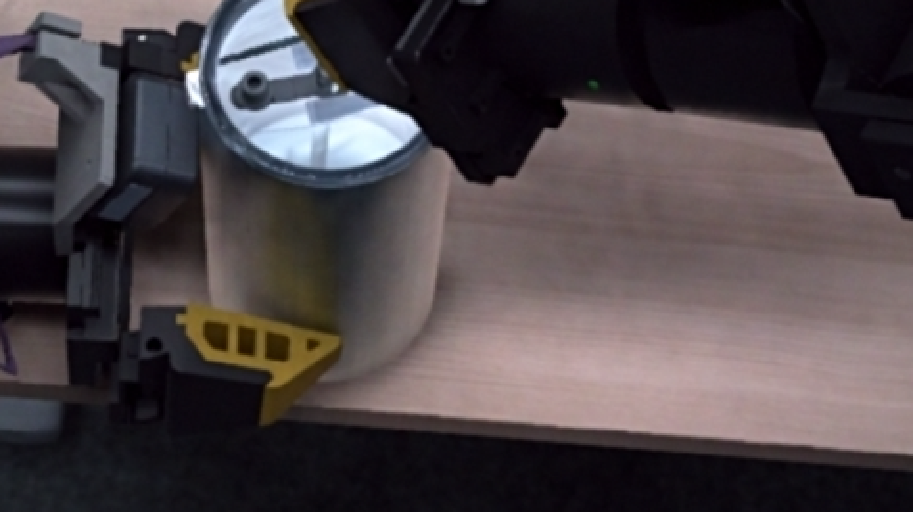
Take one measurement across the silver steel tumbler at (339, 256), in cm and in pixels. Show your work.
Real size ≈ 8.6 cm
Endpoints: (205, 235), (437, 272)
Size in pixels = √((437 − 205)² + (272 − 235)²) = 235 px
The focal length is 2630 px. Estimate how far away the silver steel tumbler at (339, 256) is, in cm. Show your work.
Distance = focal length × real size / size in pixels = 2630 × 8.6 / 235 = 96.2 cm
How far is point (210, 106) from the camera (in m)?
0.852
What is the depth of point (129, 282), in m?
0.965
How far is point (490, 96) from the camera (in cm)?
74.2
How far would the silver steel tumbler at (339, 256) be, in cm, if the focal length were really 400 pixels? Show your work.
Distance = focal length × real size / size in pixels = 400 × 8.6 / 235 = 14.6 cm
